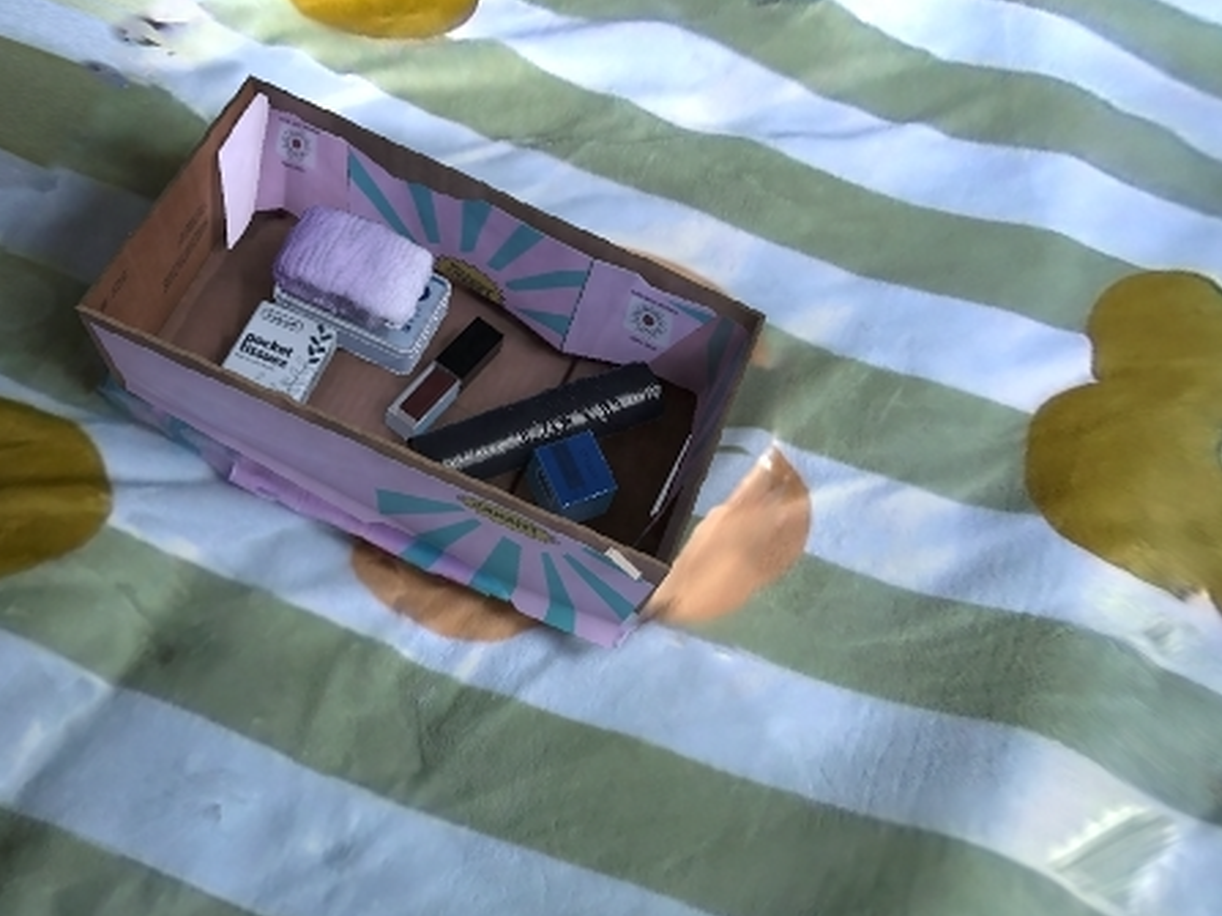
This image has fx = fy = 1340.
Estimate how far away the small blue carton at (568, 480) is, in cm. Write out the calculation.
Real span: about 4.6 cm
Edge pixels: (535, 496), (606, 464)
Span in the image = sqrt((606 - 535)^2 + (496 - 464)^2) = 78 px
Distance = focal length * real span / span in the image = 1340 * 4.6 / 78 = 79.0 cm
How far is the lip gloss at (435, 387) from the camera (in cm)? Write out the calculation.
Real span: about 8.6 cm
Edge pixels: (393, 430), (495, 328)
Span in the image = sqrt((495 - 393)^2 + (430 - 328)^2) = 144 px
Distance = focal length * real span / span in the image = 1340 * 8.6 / 144 = 80.0 cm
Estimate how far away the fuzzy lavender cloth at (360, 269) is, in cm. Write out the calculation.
Real span: about 8.2 cm
Edge pixels: (284, 239), (423, 294)
Span in the image = sqrt((423 - 284)^2 + (294 - 239)^2) = 149 px
Distance = focal length * real span / span in the image = 1340 * 8.2 / 149 = 73.7 cm
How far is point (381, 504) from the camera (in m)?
0.72
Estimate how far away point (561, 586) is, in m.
0.72
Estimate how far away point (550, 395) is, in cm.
77.5
